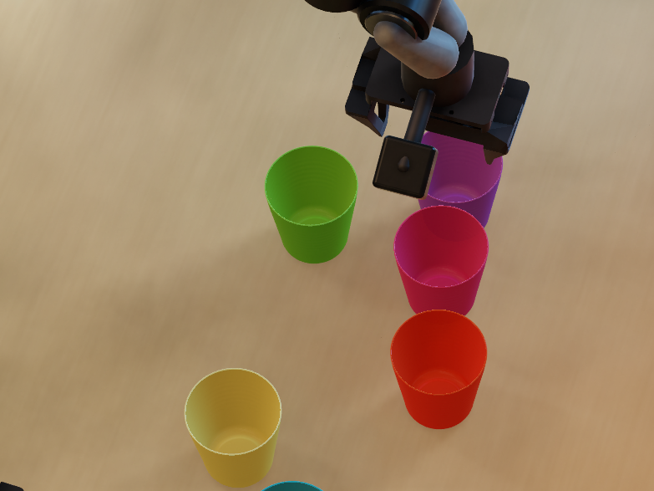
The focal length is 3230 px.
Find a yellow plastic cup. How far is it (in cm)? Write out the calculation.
Position in the image: (227, 401)
Endpoints: (233, 368), (233, 487)
Apparent size = 487 − 368 = 119 px
Actual size ≈ 9.9 cm
Distance from the camera = focal length × actual size / apparent size = 3230 × 9.9 / 119 = 268.7 cm
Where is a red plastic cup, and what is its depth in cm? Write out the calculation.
Position in the image: (438, 389)
Endpoints: (424, 311), (461, 421)
Apparent size = √((461 − 424)² + (421 − 311)²) = 116 px
Actual size ≈ 9.8 cm
Distance from the camera = focal length × actual size / apparent size = 3230 × 9.8 / 116 = 272.9 cm
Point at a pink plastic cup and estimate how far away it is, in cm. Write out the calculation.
Position in the image: (433, 265)
Endpoints: (395, 258), (485, 261)
Apparent size = √((485 − 395)² + (261 − 258)²) = 90 px
Actual size ≈ 7.4 cm
Distance from the camera = focal length × actual size / apparent size = 3230 × 7.4 / 90 = 265.6 cm
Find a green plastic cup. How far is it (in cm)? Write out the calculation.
Position in the image: (330, 192)
Endpoints: (311, 145), (311, 263)
Apparent size = 263 − 145 = 118 px
Actual size ≈ 10.0 cm
Distance from the camera = focal length × actual size / apparent size = 3230 × 10.0 / 118 = 273.7 cm
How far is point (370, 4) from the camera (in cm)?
244.7
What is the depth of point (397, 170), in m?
2.499
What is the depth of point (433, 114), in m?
2.536
